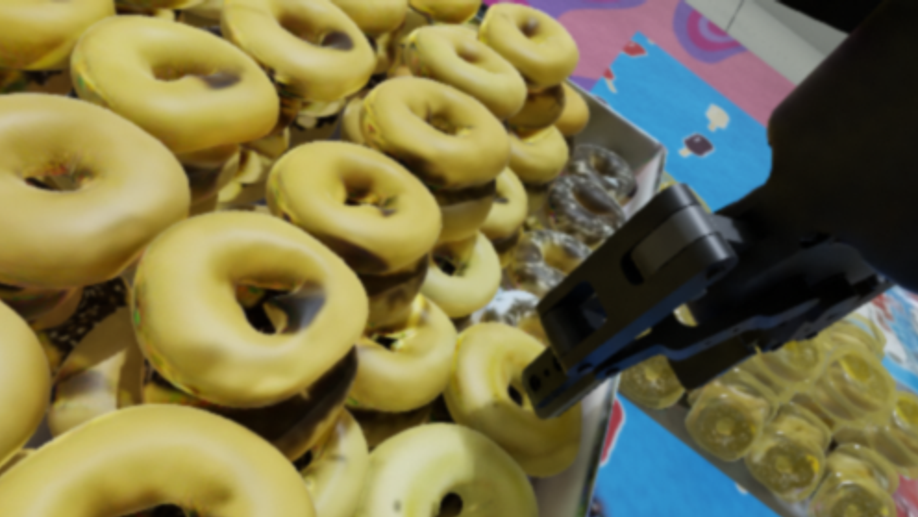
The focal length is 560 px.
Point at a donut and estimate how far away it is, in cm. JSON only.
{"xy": [208, 325], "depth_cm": 16.7}
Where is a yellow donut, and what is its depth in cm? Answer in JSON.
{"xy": [395, 490], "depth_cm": 22.1}
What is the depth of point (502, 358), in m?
0.283
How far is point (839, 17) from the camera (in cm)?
17.0
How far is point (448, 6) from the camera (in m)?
0.385
